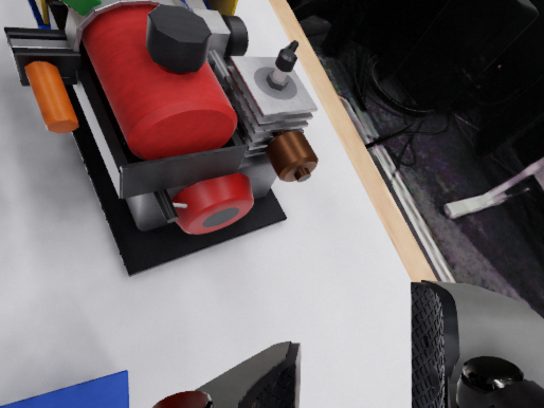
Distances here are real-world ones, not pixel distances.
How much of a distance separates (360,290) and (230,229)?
0.147m

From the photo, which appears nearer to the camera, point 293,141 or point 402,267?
point 293,141

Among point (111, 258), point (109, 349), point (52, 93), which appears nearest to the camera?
point (52, 93)

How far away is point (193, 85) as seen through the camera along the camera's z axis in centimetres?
22.0

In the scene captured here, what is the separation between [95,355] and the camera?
0.951 feet

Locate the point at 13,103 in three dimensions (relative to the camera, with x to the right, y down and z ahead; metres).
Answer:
(-0.201, -0.088, 0.364)

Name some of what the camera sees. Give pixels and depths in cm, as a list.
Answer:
- tank (174,75): 21.9 cm
- orange cylinder (50,90): 24.0 cm

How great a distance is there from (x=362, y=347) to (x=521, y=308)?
0.311m

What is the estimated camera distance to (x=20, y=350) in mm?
284

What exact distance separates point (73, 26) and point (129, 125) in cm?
7.5

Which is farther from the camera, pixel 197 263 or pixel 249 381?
pixel 197 263

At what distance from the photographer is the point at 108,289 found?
1.021 feet

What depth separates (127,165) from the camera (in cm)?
23.1

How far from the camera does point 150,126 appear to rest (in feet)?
0.711

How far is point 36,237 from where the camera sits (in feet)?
1.043

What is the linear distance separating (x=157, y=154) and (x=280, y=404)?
7.58 inches

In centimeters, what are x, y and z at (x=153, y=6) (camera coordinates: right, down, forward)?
(-6.7, -12.6, 24.1)

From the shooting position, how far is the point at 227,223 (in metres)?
0.328
